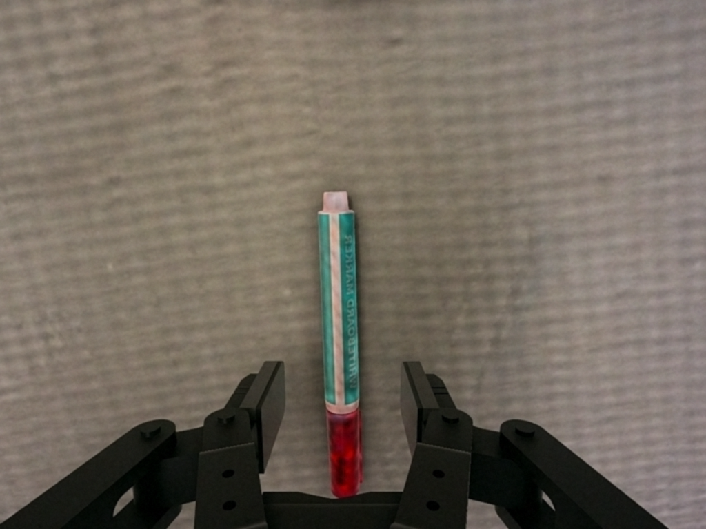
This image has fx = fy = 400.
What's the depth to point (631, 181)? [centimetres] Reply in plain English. Point (631, 181) is at a depth of 18.3cm.
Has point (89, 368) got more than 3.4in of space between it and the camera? yes
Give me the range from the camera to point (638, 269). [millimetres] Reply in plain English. In this image, the depth of point (638, 269) is roughly 191mm.
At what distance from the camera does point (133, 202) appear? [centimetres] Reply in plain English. From the viewpoint of this photo, point (133, 202) is 18.4cm away.
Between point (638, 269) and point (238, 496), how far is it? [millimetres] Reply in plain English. A string stretched from point (238, 496) to point (638, 269) would measure 198mm.
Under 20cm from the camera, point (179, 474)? yes
